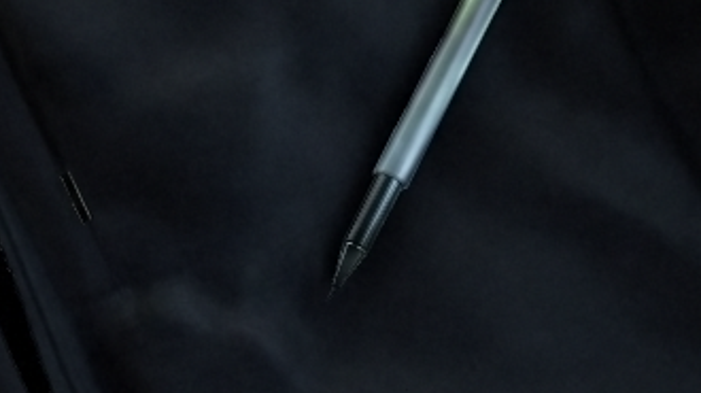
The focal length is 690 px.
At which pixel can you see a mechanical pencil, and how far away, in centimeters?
(404,154), 17.6 centimeters

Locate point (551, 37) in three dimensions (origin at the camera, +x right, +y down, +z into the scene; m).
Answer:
(0.053, -0.041, 0.200)

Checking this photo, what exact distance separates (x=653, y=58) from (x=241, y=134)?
110 millimetres

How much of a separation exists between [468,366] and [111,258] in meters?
0.09

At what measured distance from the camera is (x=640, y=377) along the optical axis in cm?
16.9

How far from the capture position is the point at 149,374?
6.02 inches

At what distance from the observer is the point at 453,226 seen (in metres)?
0.18

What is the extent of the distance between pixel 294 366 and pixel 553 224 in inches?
2.96

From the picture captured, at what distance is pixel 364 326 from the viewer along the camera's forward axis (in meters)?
0.17

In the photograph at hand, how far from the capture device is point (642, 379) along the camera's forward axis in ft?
0.55

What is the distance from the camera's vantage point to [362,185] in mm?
183

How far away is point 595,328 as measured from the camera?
17.3cm

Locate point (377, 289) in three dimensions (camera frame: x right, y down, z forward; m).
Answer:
(0.006, 0.024, 0.174)

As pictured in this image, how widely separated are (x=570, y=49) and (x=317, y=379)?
11.2 cm

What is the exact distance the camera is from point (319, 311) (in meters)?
0.17
